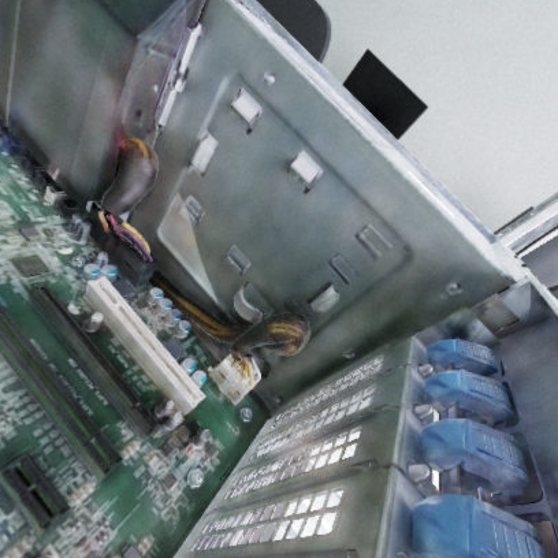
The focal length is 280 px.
the surface at 378,462 or the surface at 290,395 farther away: the surface at 290,395
camera range to the surface at 259,173: 13.3 cm
distance the surface at 259,173 to the surface at 263,506: 13.3 cm
the surface at 263,506 or the surface at 283,183 in front: the surface at 263,506
depth reading for the surface at 309,81: 10.8 cm
